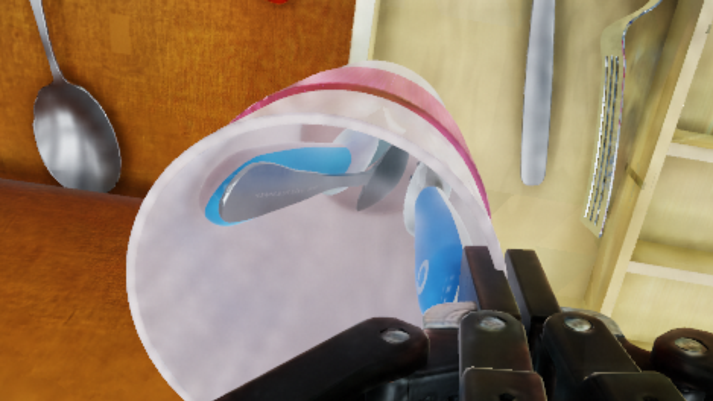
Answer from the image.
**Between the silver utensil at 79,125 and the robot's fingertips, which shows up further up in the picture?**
The silver utensil at 79,125.

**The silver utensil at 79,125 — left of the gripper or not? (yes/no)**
Yes.

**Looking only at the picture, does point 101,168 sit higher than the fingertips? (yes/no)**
Yes.

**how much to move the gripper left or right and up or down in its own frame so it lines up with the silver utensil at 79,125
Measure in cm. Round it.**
Left: 25 cm, down: 4 cm.

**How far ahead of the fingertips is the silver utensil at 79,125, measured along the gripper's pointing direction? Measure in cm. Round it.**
34 cm.

